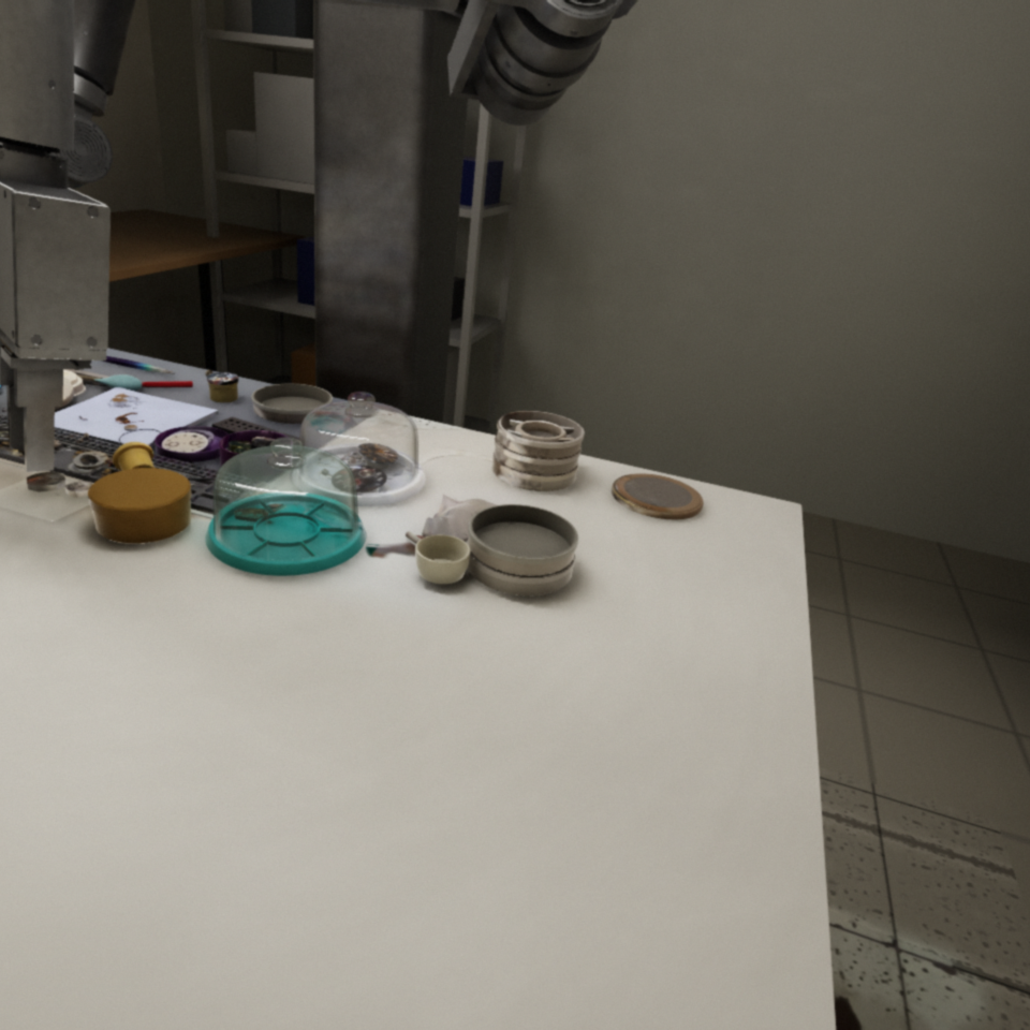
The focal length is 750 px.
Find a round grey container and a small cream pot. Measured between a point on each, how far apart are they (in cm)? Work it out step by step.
Round grey container: pixel (527, 540), depth ≈ 48.0 cm
Small cream pot: pixel (439, 554), depth ≈ 47.0 cm
Offset in the image plane ≈ 5.6 cm
Depth offset = 48.0 - 47.0 = 1.0 cm
Total distance = √(offset in the image plane² + depth offset²) = √(5.6² + 1.0²) = 5.7 cm
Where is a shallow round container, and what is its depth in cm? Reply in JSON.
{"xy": [281, 402], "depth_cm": 67.9}
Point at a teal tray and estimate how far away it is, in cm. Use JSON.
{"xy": [275, 565], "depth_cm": 43.8}
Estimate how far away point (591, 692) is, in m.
0.38
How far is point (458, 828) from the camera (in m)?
0.30
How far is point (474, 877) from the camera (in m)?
0.28
